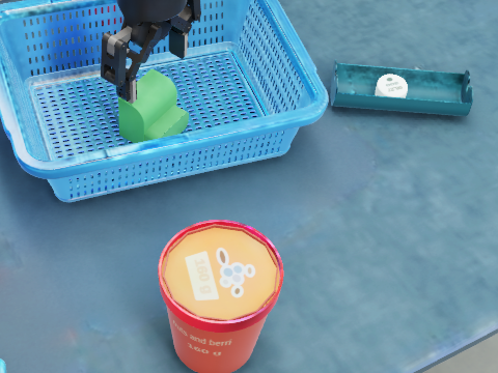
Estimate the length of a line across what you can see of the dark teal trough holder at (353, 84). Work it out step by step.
Actual span ≈ 18.1 cm
Edges: (330, 82), (473, 93)
Span in the image = √((473 − 330)² + (93 − 82)²) = 143 px
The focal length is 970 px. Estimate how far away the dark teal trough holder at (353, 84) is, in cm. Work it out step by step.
Depth = focal length × actual span ÷ span in the image = 970 × 18.1 ÷ 143 = 122.8 cm
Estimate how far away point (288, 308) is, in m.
1.024
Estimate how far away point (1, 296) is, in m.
0.995
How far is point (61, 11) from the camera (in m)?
1.156
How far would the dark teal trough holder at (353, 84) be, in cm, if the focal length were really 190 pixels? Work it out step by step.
Depth = focal length × actual span ÷ span in the image = 190 × 18.1 ÷ 143 = 24.0 cm
